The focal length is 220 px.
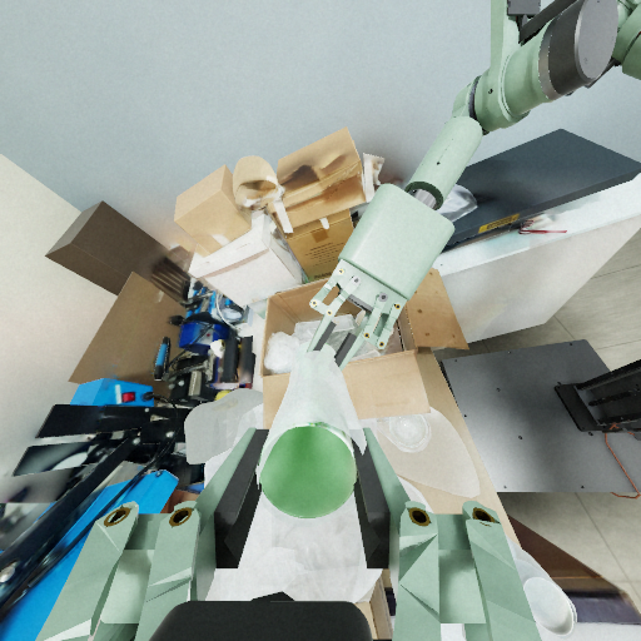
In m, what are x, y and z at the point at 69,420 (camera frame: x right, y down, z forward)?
(-0.528, 0.209, 0.457)

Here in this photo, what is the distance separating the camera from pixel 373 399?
0.469 metres

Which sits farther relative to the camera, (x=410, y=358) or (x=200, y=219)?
(x=200, y=219)

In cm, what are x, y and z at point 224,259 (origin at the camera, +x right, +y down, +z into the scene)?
(-28.5, -18.1, 64.7)

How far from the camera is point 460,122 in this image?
232 mm

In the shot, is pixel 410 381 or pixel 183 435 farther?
pixel 183 435

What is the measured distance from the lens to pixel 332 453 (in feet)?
0.478

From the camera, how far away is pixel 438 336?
0.489 meters

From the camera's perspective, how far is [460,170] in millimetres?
238

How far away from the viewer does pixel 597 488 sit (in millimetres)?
737

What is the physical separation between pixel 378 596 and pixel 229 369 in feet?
2.052

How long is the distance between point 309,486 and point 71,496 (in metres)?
0.615

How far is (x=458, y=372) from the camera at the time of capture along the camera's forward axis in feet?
3.435

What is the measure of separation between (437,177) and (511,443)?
3.615ft

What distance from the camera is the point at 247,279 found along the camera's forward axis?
747mm

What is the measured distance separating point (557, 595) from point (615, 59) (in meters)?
0.775

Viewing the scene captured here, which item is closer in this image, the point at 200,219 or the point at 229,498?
the point at 229,498

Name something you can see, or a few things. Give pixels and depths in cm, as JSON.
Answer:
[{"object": "tan curved packaging", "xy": [257, 189], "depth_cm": 62.6}, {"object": "green flute glass", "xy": [307, 442], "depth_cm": 16.3}, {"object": "small brown carton", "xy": [205, 202], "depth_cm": 56.3}]
